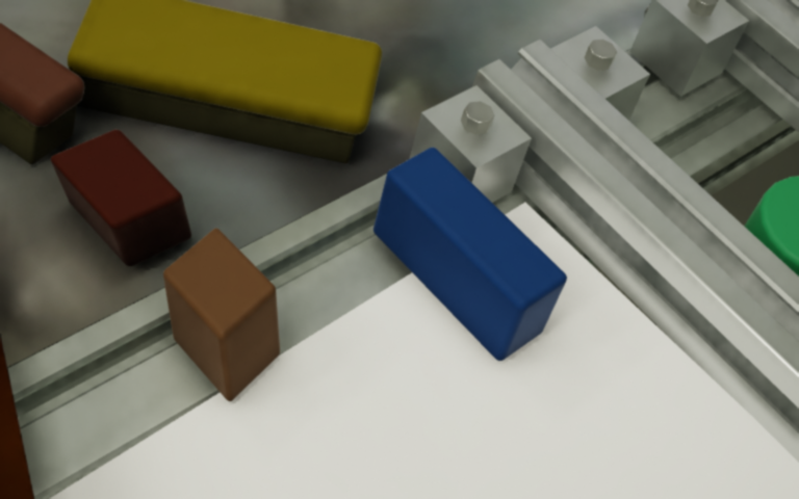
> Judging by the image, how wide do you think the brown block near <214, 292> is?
4.0cm.
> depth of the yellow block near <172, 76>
39.4cm.
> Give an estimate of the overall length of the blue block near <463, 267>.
6.6cm.
